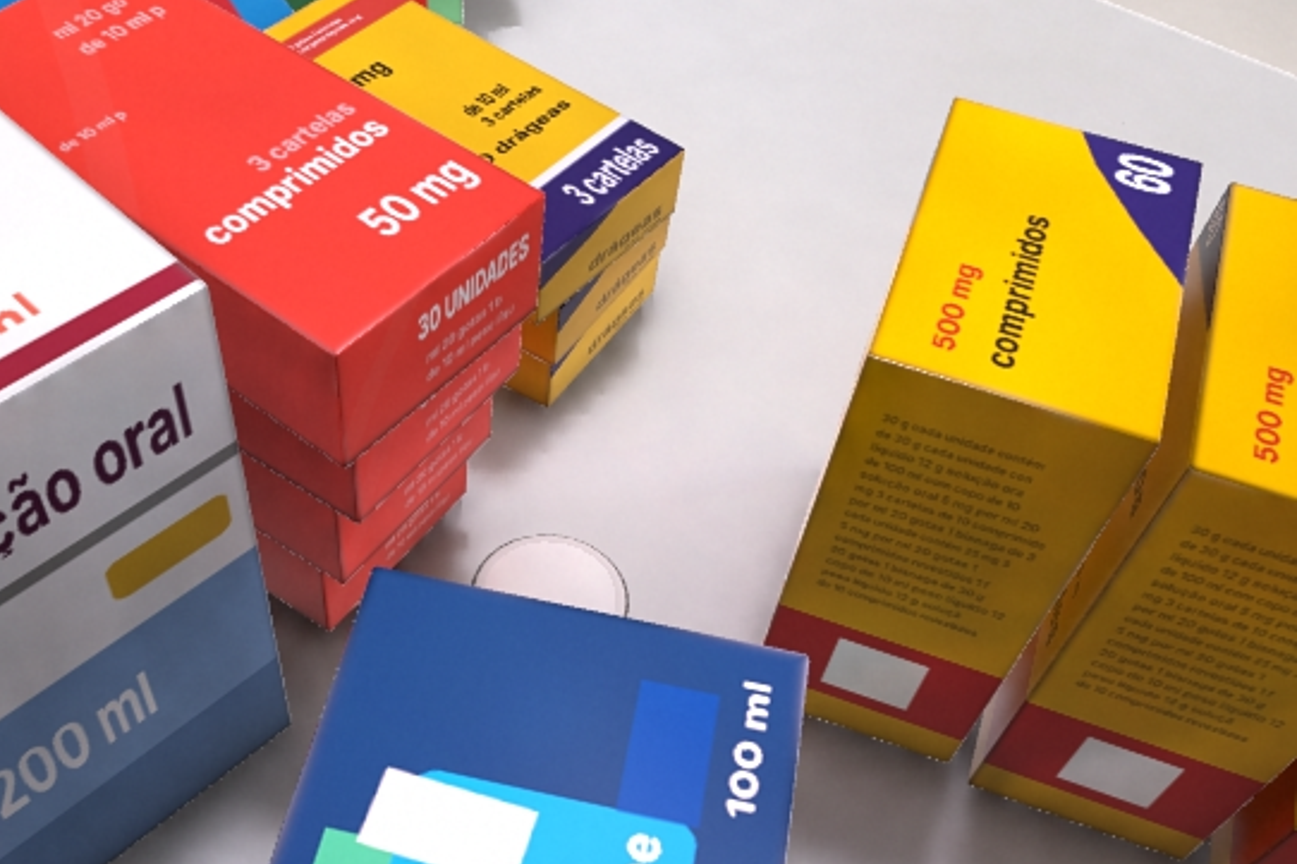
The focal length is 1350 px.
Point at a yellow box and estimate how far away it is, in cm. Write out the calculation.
Position in the image: (958, 575)
Edge pixels: (888, 744), (1104, 136)
Apparent span = √((1104 - 888)² + (744 - 136)²) = 645 px
Real span ≈ 14.0 cm
Distance = focal length · real span / apparent span = 1350 · 14.0 / 645 = 29.3 cm
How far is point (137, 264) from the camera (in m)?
0.210
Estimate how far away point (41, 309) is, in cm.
20.4
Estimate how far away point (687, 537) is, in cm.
36.1
